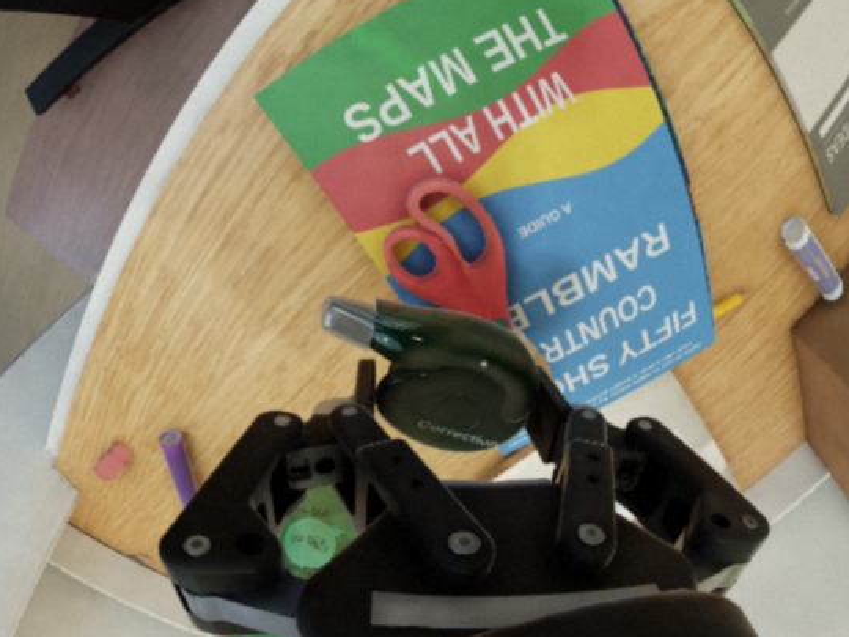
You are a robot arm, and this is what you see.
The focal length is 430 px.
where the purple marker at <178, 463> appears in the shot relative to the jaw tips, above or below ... Below.
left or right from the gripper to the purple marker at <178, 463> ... Left.
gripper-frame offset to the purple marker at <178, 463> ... 7.0 inches left, then 4.5 inches down, then 3.3 inches forward.
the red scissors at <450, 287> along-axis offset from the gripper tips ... 1.1 inches.
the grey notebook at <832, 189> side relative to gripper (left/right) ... Right.
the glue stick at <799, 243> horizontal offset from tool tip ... 9.7 inches right.
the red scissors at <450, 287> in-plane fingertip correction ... 0.1 inches right, then 1.2 inches up.
